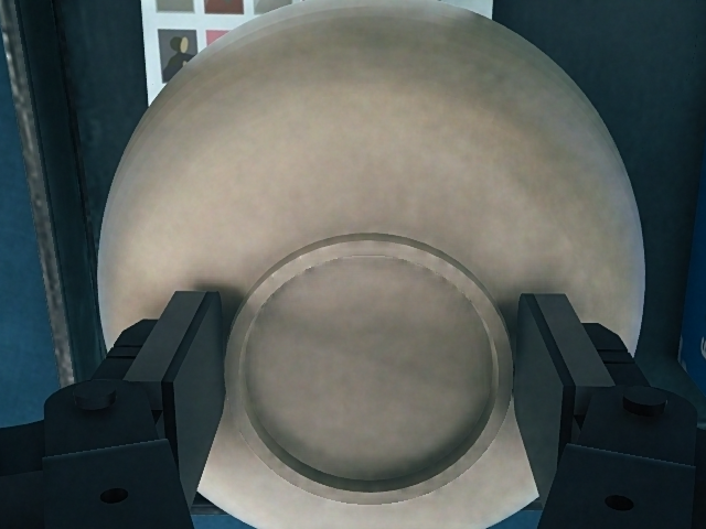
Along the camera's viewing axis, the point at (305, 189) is 6.0 inches out.
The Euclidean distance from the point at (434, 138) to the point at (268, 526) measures 3.2 inches.
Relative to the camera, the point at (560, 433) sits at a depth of 4.8 inches.
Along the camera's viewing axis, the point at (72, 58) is 10.9 inches out.
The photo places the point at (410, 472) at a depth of 6.5 inches.
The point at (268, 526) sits 7.1 inches from the camera.
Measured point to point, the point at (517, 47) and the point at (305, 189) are 2.3 inches apart.
